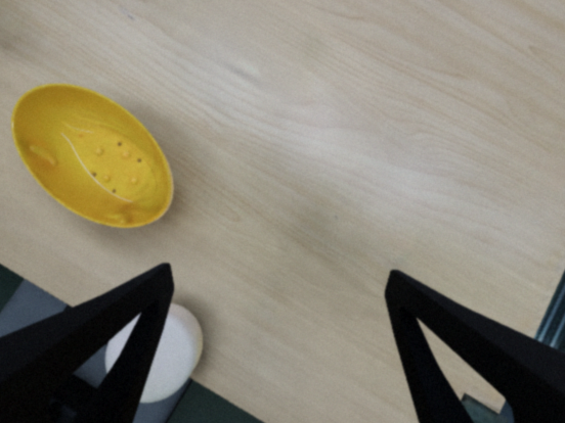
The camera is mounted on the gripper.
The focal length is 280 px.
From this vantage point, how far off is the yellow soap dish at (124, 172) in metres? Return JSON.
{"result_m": 0.225}
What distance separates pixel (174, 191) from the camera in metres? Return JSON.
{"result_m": 0.247}
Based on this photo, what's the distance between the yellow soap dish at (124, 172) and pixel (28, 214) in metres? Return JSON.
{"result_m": 0.098}
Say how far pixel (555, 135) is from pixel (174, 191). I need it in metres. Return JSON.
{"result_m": 0.361}
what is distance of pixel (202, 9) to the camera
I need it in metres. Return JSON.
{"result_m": 0.265}
